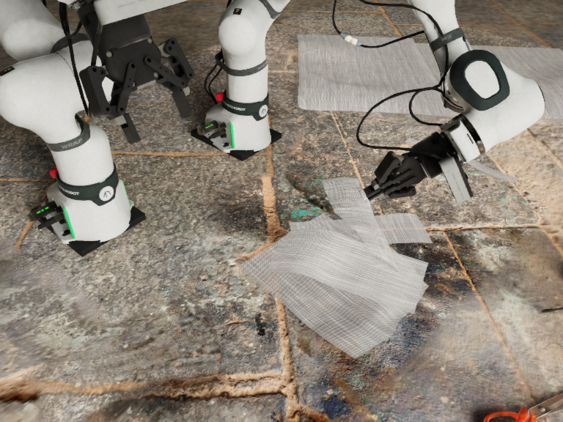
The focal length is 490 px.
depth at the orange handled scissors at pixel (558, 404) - 80.6 centimetres.
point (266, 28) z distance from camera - 116.9 centimetres.
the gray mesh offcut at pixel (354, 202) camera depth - 97.8 centimetres.
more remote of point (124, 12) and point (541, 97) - Point (541, 97).
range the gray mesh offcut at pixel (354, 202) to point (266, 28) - 49.4 centimetres.
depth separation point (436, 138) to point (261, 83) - 31.7 centimetres.
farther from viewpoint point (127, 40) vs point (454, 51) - Point (454, 51).
